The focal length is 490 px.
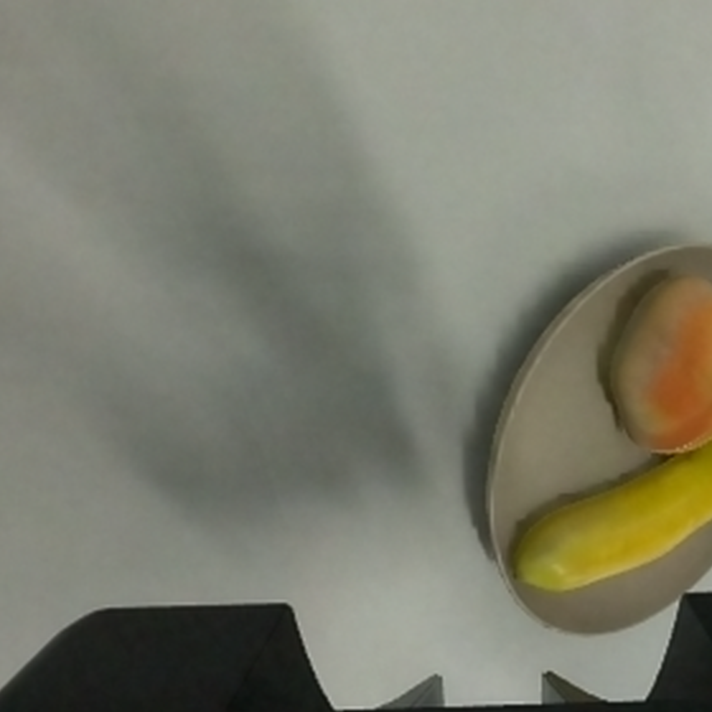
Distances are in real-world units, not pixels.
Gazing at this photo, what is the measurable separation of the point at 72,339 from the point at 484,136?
0.523 ft

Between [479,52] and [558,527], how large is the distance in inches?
8.34

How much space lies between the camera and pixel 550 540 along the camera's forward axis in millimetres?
216

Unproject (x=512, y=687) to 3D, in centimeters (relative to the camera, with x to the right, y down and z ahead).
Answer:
(10.3, 20.3, 27.4)

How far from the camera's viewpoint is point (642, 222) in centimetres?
22.2

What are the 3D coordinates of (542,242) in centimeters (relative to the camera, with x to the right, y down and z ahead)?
(9.3, -5.2, 21.2)

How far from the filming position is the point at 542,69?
194mm

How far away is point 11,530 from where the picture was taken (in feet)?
0.635

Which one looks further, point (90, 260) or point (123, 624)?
point (90, 260)

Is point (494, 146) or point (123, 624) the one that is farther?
point (494, 146)

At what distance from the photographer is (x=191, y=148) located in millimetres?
178

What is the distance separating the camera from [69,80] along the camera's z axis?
0.555 feet

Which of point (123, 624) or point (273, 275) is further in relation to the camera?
point (273, 275)

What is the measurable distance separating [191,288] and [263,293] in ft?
0.070

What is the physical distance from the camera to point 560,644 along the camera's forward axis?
10.91 inches

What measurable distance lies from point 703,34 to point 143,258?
267 mm

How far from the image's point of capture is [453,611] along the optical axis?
0.813 feet
